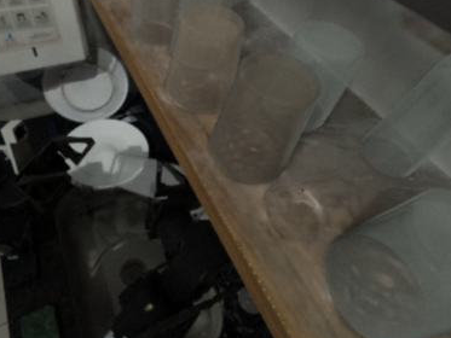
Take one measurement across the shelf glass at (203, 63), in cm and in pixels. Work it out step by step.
True size ≈ 12.7 cm
Opposite edges: (193, 112), (216, 5)
Size in pixels = √((216 − 193)² + (112 − 5)²) = 109 px
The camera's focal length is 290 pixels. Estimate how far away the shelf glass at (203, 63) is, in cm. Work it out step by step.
Depth = focal length × true size / size in pixels = 290 × 12.7 / 109 = 33.8 cm
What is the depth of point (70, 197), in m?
0.94
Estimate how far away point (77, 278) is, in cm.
87.6
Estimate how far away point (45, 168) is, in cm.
51.3
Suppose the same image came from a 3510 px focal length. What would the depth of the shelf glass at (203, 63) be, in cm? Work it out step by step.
Depth = focal length × true size / size in pixels = 3510 × 12.7 / 109 = 409.0 cm
